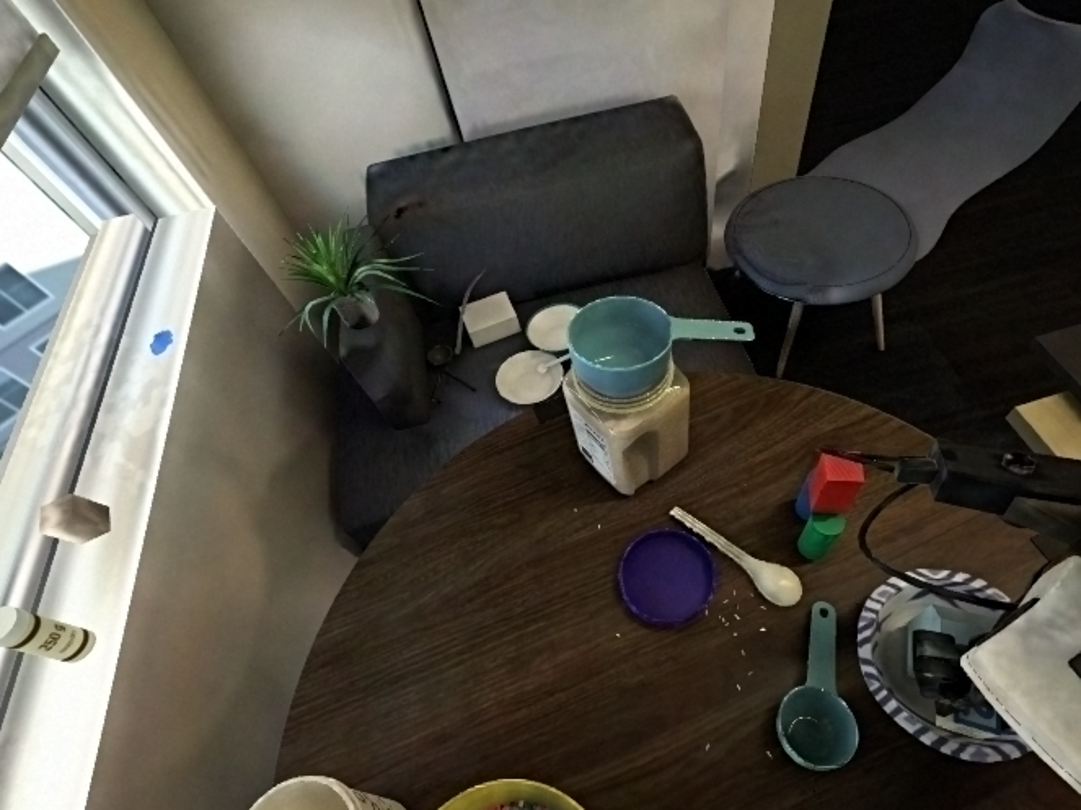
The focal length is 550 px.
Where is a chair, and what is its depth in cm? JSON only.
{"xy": [825, 212], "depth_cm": 165.1}
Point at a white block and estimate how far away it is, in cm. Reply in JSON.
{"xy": [491, 318], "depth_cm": 156.2}
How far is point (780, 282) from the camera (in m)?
1.536
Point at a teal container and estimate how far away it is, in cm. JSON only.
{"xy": [623, 362], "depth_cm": 52.0}
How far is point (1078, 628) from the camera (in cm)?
22.9
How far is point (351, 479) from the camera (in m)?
1.439
